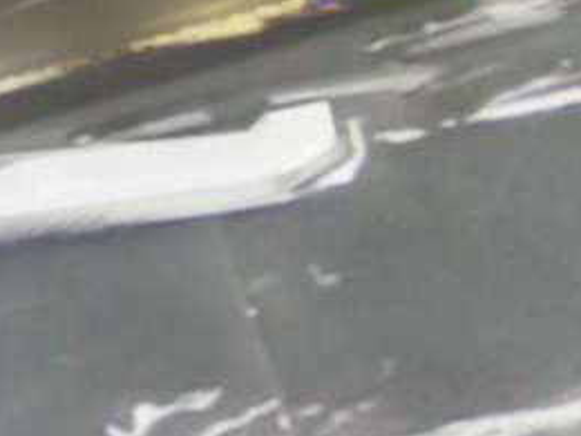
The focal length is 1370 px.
What depth does the camera see the spot at pixel (251, 285) at?
about 591 mm
camera to the spot at pixel (229, 410) distance pls
about 558 mm
Guess how far the spot at pixel (199, 59) is from the lens.
about 647 mm
